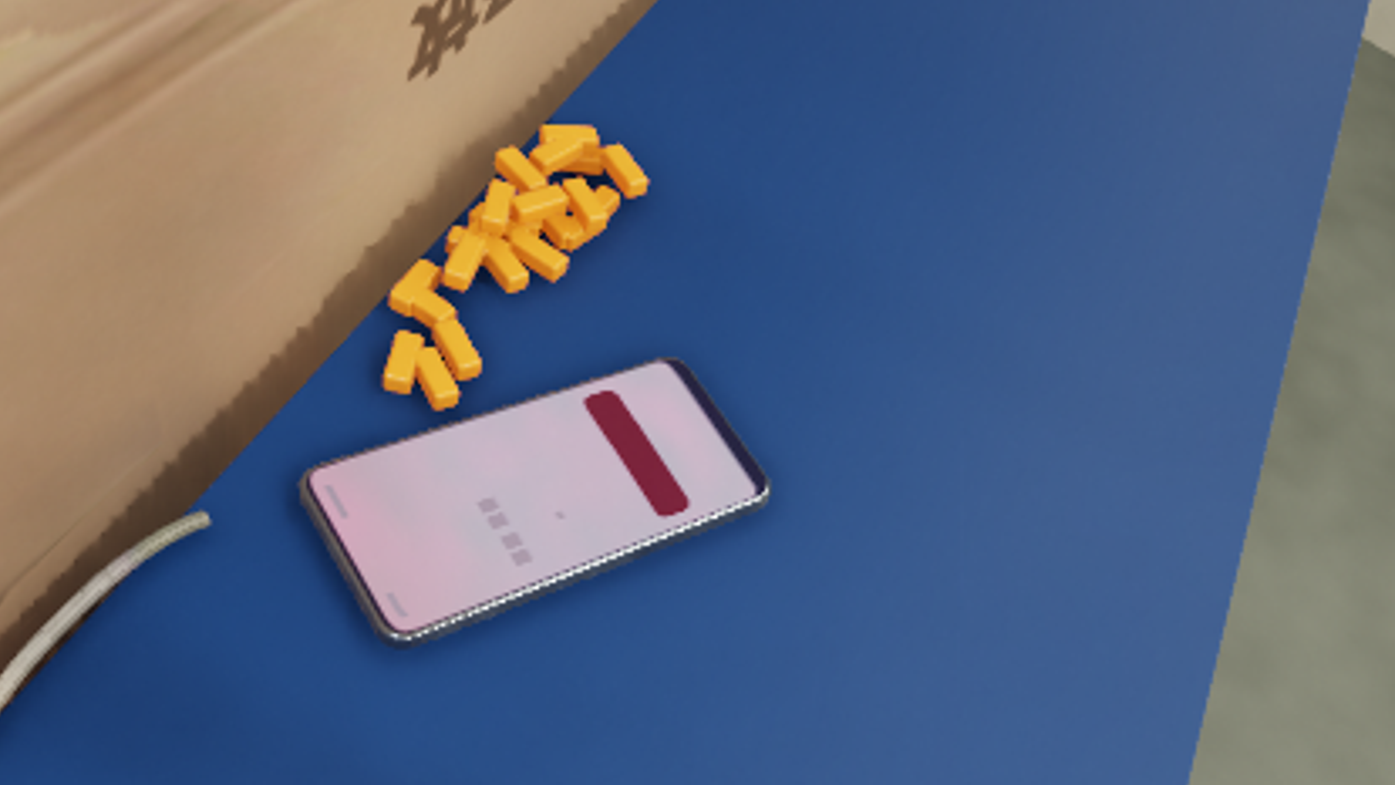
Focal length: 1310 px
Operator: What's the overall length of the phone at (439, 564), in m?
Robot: 0.157 metres
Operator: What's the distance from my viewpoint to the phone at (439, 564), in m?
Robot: 0.441 metres
